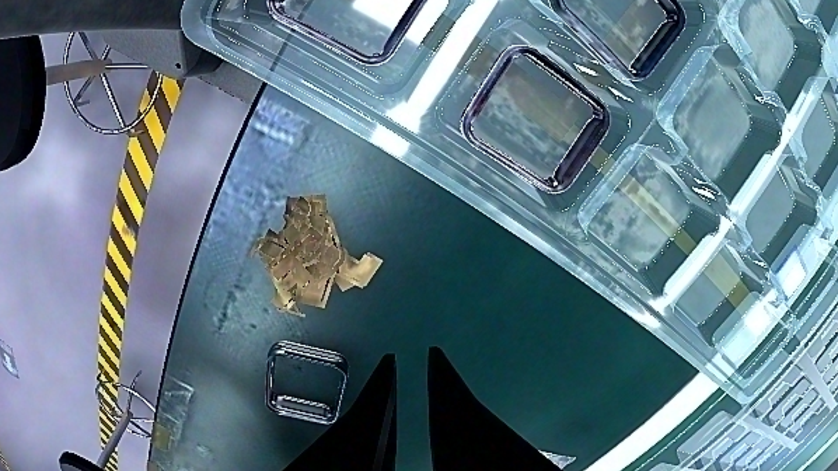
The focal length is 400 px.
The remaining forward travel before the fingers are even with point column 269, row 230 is 6.2 cm.
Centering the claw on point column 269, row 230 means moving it 5.9 cm to the left and 1.6 cm up.
